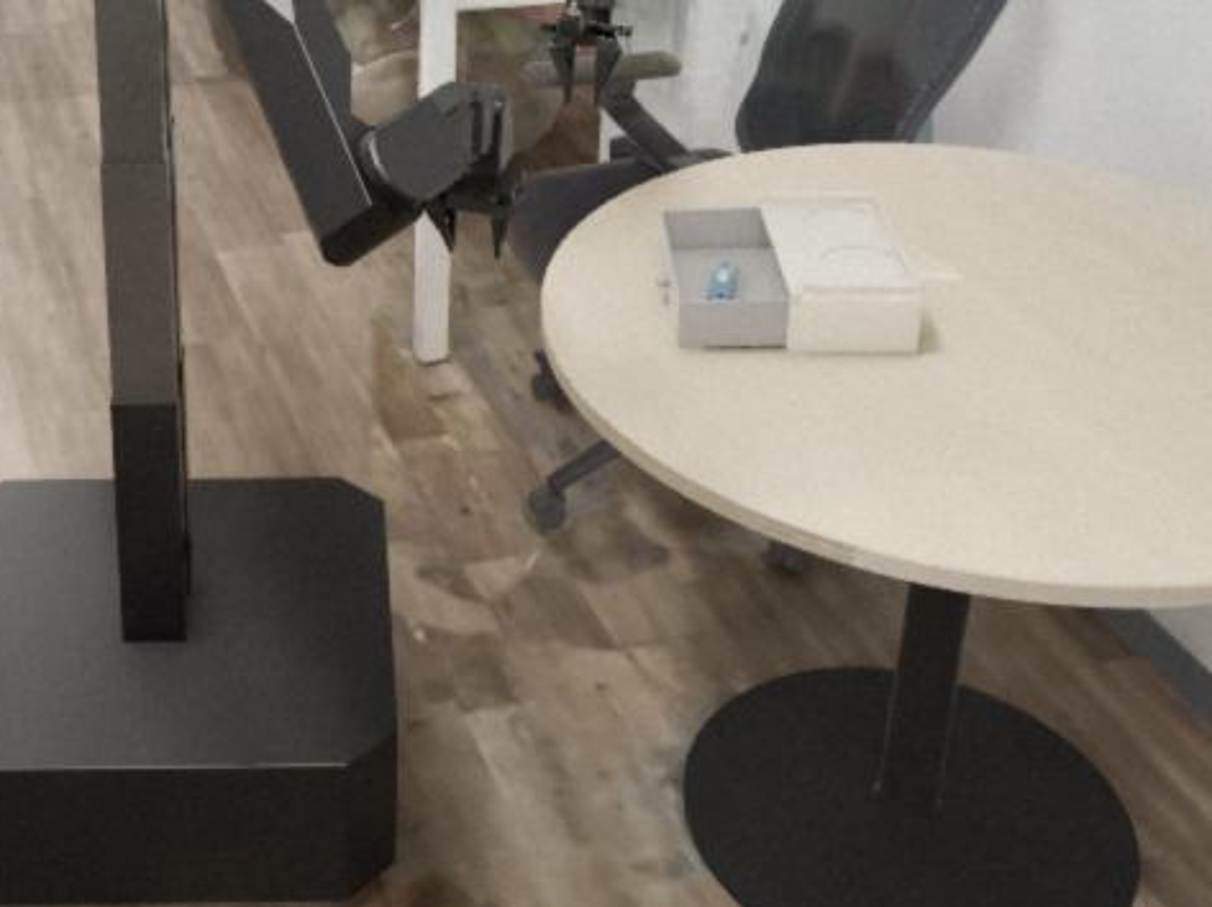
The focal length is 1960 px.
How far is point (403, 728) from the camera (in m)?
2.692
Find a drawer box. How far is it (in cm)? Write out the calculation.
Position in the image: (834, 303)
Edges: (663, 271), (914, 271)
Size in pixels = 914 - 663 = 251 px
Real size ≈ 27.8 cm
Depth = focal length × real size / size in pixels = 1960 × 27.8 / 251 = 217.1 cm
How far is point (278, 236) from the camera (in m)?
4.075
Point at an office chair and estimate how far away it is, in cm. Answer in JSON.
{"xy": [880, 78], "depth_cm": 305.8}
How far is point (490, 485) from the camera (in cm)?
323.9
